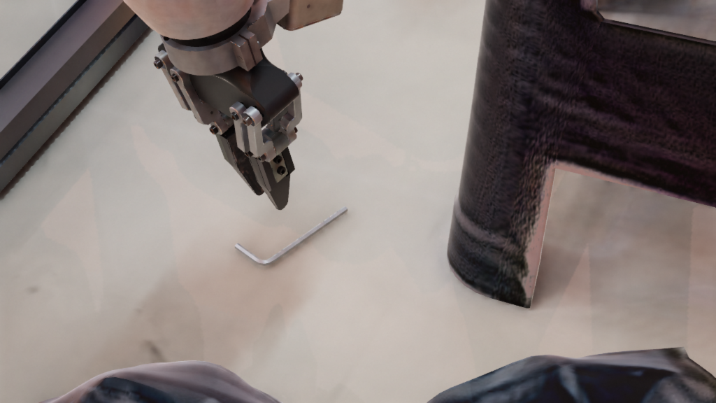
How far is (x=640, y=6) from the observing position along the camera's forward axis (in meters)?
1.167

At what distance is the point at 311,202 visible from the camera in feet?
3.373

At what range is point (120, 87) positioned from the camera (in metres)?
1.132

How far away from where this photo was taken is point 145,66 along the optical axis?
114.9cm

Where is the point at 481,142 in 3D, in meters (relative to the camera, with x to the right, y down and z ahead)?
(0.072, -0.034, 0.900)

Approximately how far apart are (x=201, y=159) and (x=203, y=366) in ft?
0.846

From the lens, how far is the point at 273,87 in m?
0.841

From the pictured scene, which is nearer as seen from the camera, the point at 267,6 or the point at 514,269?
the point at 267,6

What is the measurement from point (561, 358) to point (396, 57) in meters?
0.398

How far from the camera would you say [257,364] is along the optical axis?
925 millimetres

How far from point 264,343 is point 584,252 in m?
0.211

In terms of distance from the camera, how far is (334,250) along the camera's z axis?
993 millimetres

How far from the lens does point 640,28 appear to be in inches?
31.53

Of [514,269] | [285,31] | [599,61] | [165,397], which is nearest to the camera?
[165,397]

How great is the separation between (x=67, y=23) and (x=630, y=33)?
468 millimetres

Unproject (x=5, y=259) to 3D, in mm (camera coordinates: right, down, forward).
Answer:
(-229, 38, 1006)

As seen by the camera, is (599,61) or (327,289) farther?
(327,289)
